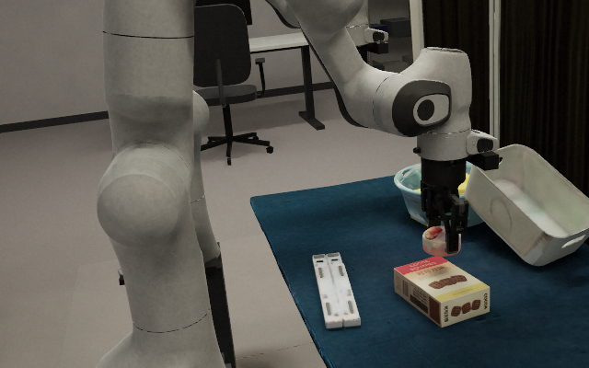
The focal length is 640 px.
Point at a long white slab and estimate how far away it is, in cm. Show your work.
Position in the image: (343, 304)
Endpoints: (319, 293), (351, 287)
Apparent span = sqrt((351 - 319)**2 + (293 - 287)**2) = 33 px
True span ~ 6.2 cm
Distance = focal length * true span / apparent span = 640 * 6.2 / 33 = 120.2 cm
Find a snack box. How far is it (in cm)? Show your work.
Position in the image: (458, 296)
Endpoints: (400, 266), (479, 315)
Apparent span = sqrt((479 - 400)**2 + (315 - 266)**2) = 93 px
True span ~ 16.5 cm
Distance = focal length * true span / apparent span = 640 * 16.5 / 93 = 113.5 cm
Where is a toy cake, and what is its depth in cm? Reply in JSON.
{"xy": [437, 242], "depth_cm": 110.6}
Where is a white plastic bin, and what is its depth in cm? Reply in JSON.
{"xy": [537, 226], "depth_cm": 118.1}
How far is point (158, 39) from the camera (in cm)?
74.4
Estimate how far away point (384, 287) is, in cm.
122.0
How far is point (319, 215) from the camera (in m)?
1.60
